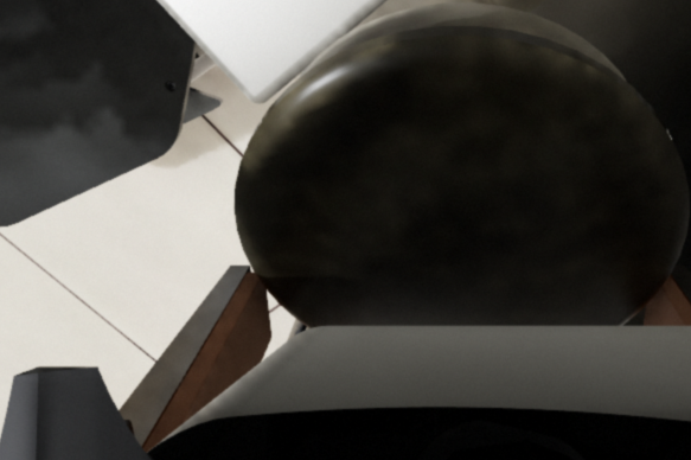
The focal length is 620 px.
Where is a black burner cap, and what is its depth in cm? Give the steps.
Location: (507, 203)
Edge pixels: (239, 166), (682, 163)
Size in the image = √((682 - 239)² + (166 - 163)²) = 443 px
Actual size ≈ 6.8 cm
Depth = focal length × actual size / size in the image = 620 × 6.8 / 443 = 9.5 cm
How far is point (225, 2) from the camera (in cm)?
19.3
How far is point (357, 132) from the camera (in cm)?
9.0
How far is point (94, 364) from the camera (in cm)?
136.5
